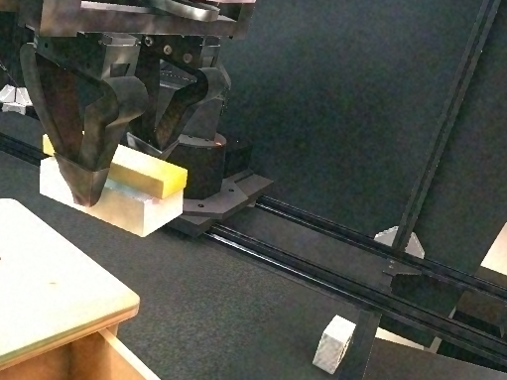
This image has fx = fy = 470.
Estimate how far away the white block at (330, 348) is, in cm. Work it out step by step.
True size ≈ 5.0 cm
Edges: (323, 369), (343, 318)
Size in the image = √((343 − 323)² + (369 − 318)²) = 55 px
Depth = focal length × true size / size in the image = 470 × 5.0 / 55 = 42.7 cm
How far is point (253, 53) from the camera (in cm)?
79.5
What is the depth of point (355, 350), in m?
0.48
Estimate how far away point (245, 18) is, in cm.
27.2
